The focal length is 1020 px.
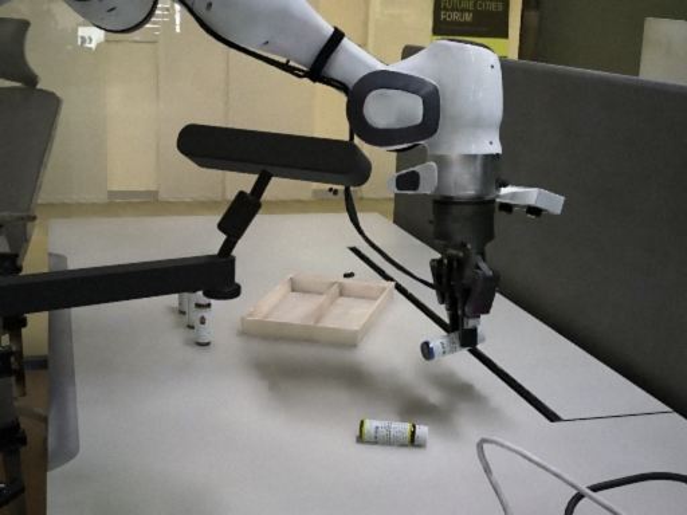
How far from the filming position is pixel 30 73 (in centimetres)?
263.0

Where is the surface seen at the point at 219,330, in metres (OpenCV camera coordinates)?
(-0.189, 0.111, 1.557)

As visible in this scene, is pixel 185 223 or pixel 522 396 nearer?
pixel 522 396

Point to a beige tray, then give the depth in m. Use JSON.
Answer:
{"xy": [314, 310], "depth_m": 1.596}

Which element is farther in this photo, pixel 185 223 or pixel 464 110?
pixel 185 223

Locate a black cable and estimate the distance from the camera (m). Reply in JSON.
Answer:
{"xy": [619, 482], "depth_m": 0.830}

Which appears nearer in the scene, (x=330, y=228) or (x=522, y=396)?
(x=522, y=396)

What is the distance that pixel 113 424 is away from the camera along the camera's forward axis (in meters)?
1.20

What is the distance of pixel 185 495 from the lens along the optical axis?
1037mm

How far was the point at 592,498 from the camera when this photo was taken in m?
0.78

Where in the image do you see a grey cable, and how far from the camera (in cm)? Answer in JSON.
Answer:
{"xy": [523, 455], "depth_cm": 82.9}

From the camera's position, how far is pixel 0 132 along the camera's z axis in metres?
2.70

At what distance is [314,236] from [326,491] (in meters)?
1.18

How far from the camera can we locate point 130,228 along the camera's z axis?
2.22 m

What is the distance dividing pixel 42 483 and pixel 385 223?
1.11m

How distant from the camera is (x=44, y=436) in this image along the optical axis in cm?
275.7

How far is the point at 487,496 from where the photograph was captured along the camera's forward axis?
1.06m

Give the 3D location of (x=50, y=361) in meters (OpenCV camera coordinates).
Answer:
(-0.410, 0.146, 1.431)

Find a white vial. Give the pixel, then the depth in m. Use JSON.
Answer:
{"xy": [443, 341], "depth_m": 1.213}

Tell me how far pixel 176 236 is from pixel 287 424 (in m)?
1.01

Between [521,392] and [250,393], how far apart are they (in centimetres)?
35.9
